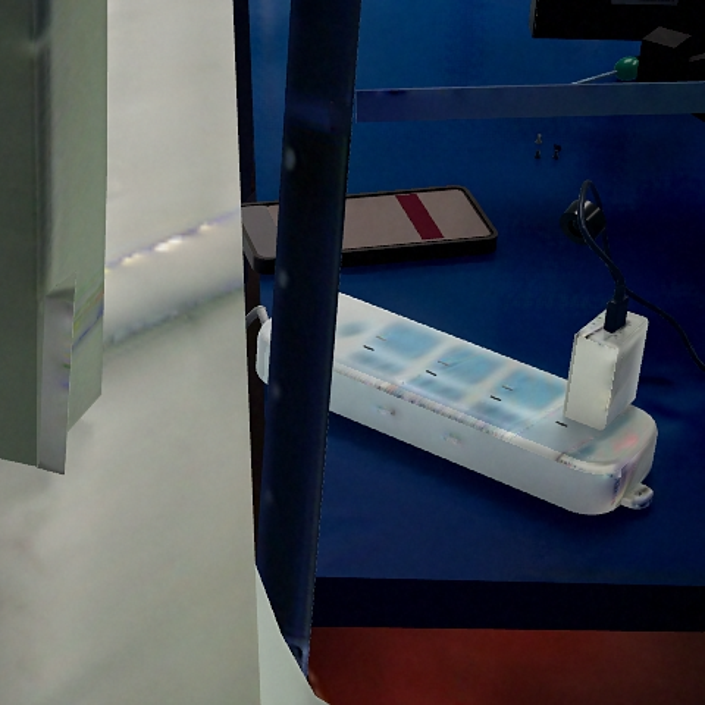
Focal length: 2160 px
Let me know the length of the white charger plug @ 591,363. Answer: 82 mm.
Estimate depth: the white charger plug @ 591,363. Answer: 1175 mm.
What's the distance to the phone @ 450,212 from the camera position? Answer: 1442 mm.
